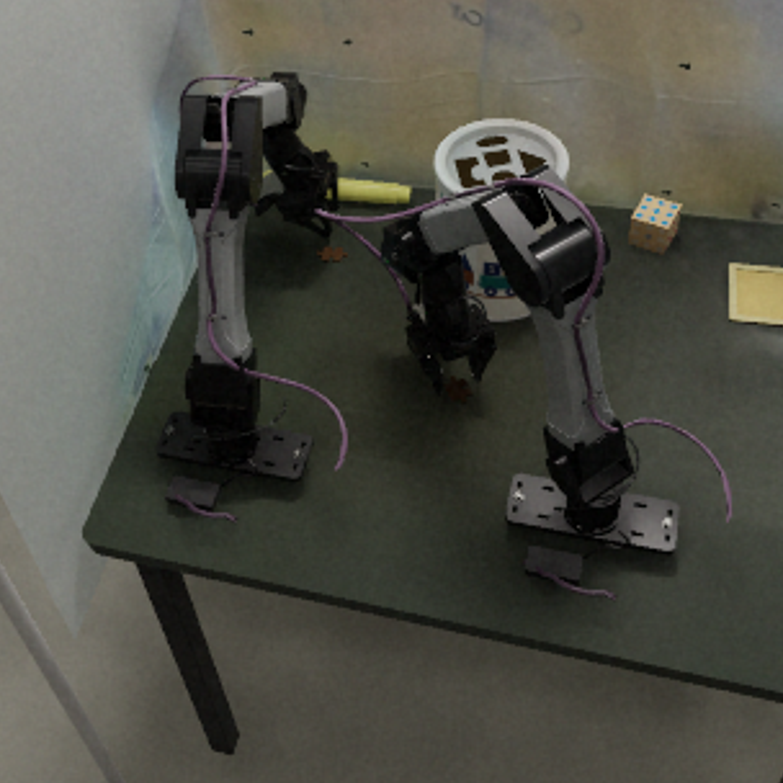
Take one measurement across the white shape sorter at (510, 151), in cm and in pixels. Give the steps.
Real size ≈ 17.5 cm
Endpoints: (435, 160), (563, 146)
Size in the image = √((563 - 435)² + (160 - 146)²) = 129 px
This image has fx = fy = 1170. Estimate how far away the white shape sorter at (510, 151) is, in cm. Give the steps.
Depth = focal length · real size / size in the image = 1170 · 17.5 / 129 = 158.7 cm
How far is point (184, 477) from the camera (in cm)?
151.4
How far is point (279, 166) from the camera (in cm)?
165.6
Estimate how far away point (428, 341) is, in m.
1.501
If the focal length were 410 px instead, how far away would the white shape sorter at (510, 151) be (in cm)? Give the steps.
Depth = focal length · real size / size in the image = 410 · 17.5 / 129 = 55.6 cm
